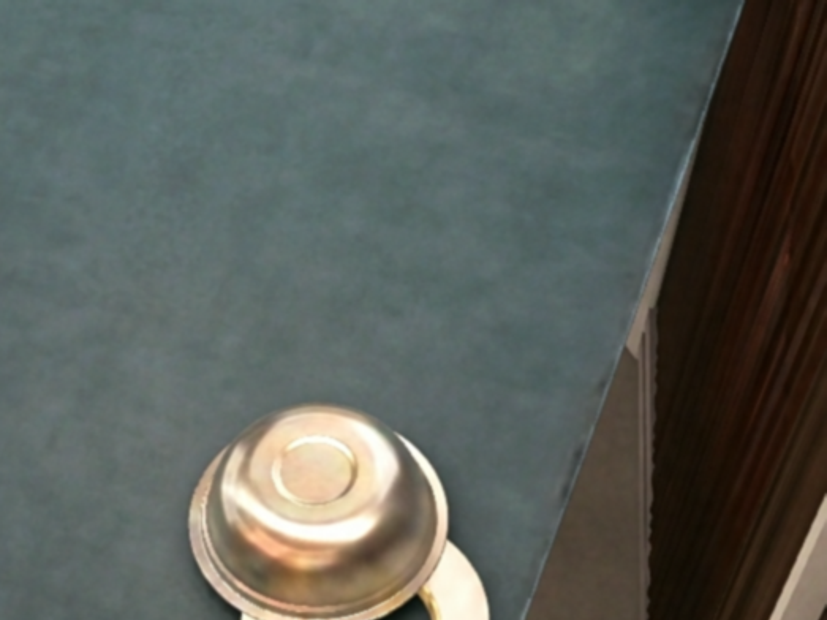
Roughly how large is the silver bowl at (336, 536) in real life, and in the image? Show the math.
Physical size ≈ 11.9 cm
Opposite edges: (234, 607), (403, 438)
Size in the image = sqrt((403 - 234)^2 + (607 - 438)^2) = 239 px
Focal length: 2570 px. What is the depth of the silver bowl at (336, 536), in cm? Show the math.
Distance from the camera = focal length * physical size / size in the image = 2570 * 11.9 / 239 = 128.0 cm
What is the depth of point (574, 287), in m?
1.38
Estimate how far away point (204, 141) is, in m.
1.44
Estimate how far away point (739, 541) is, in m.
1.59
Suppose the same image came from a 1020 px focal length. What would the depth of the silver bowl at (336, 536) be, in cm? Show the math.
Distance from the camera = focal length * physical size / size in the image = 1020 * 11.9 / 239 = 50.8 cm
